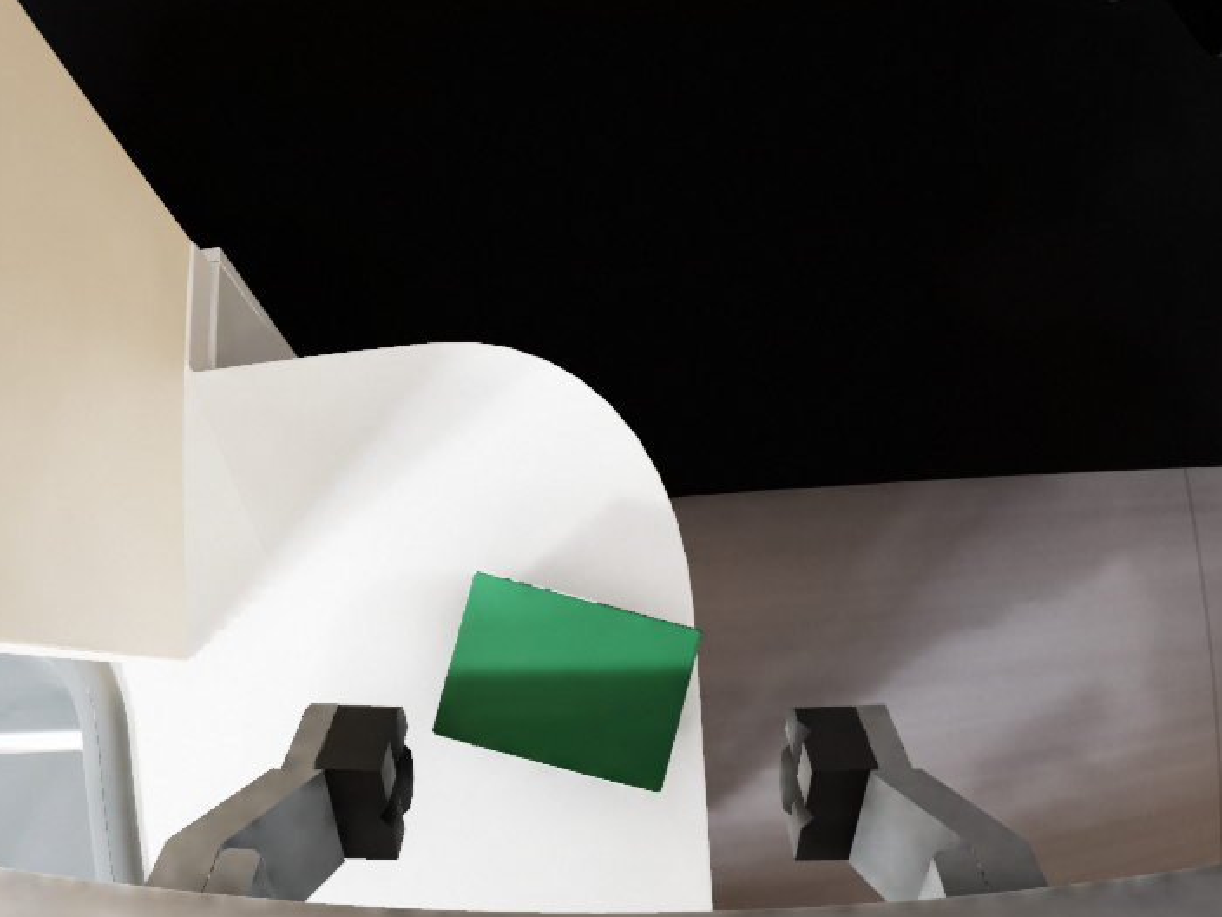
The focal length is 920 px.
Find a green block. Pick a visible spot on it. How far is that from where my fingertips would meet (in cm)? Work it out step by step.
Where the fingertips would meet: at (596, 736), depth: about 14.1 cm
Green block: at (573, 704), depth: about 14.0 cm
Ahead = object depth - fingertip depth = 14.0 - 14.1 = -0.1 cm
Right of the fingertips: about -0.4 cm
Down from the fingertips: about -0.5 cm
Straight-line distance = sqrt(ahead^2 + right^2 + down^2) = sqrt((-0.1)^2 + (-0.4)^2 + (-0.5)^2) = 0.6 cm
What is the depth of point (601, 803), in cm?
17.7
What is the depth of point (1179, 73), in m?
0.841
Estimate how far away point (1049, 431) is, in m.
0.773
